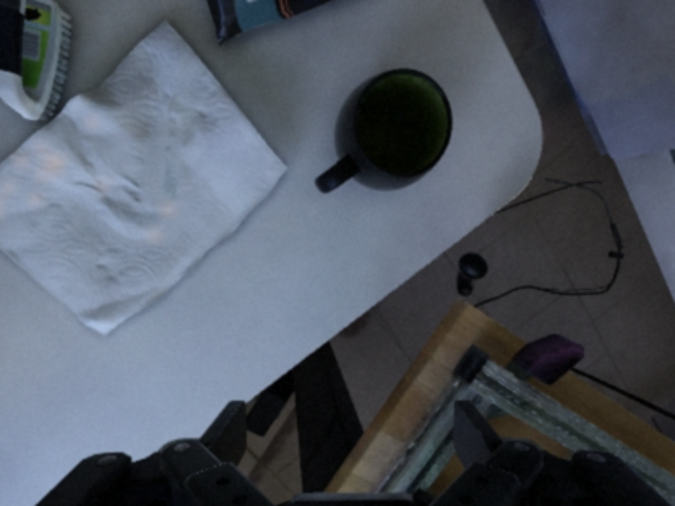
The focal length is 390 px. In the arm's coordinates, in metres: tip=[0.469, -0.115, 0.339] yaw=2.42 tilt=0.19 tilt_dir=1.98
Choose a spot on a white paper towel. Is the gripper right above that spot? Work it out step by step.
White paper towel: pixel (141, 180)
Spot straight below the gripper: (306, 286)
Gap right in the image ≈ -0.168 m
Gap up in the image ≈ 0.118 m
Image right, in the arm's axes = (cos(yaw), sin(yaw)) = (cos(2.42), sin(2.42)) = (-0.751, 0.661)
Image up, in the arm's axes = (-sin(yaw), cos(yaw)) = (-0.661, -0.751)
Move = gap right · image right + gap up · image up = -0.168 · (-0.751, 0.661) + 0.118 · (-0.661, -0.751) = (0.048, -0.200) m
Target = tip + move = (0.469, -0.115) + (0.048, -0.200) = (0.517, -0.315) m
Length of the move = √(0.048² + (-0.200)²) = 0.206 m
Lined up (within 0.02 m)? 0.206 ≥ 0.02, so no
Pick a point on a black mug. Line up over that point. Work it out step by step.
Black mug: pixel (378, 151)
Spot straight below the gripper: (306, 286)
Gap right in the image ≈ 0.085 m
Gap up in the image ≈ 0.152 m
Image right, in the arm's axes = (cos(yaw), sin(yaw)) = (cos(2.42), sin(2.42)) = (-0.751, 0.661)
Image up, in the arm's axes = (-sin(yaw), cos(yaw)) = (-0.661, -0.751)
Move = gap right · image right + gap up · image up = 0.085 · (-0.751, 0.661) + 0.152 · (-0.661, -0.751) = (-0.164, -0.058) m
Target = tip + move = (0.469, -0.115) + (-0.164, -0.058) = (0.305, -0.173) m
Length of the move = √((-0.164)² + (-0.058)²) = 0.174 m
Lined up already (within 0.02 m)? 0.174 ≥ 0.02, so no
